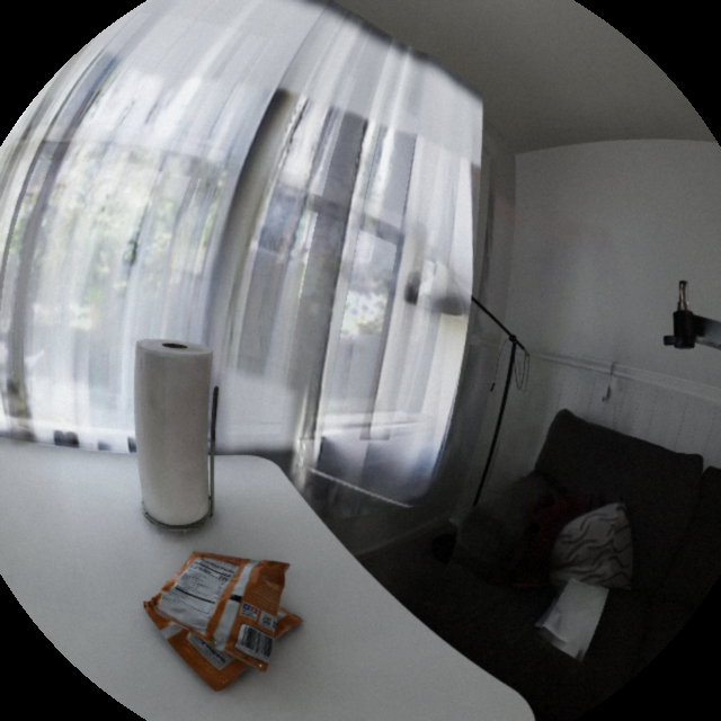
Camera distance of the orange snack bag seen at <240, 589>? Somewhere near 8.6 inches.
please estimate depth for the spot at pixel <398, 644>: Approximately 9.0 inches.
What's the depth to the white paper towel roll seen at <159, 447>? The camera is 12.5 inches from the white paper towel roll seen at <159, 447>.
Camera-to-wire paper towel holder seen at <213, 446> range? Estimated at 15.6 inches.
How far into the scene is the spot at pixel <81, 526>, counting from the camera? It's 9.5 inches away.
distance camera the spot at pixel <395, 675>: About 7.1 inches from the camera.
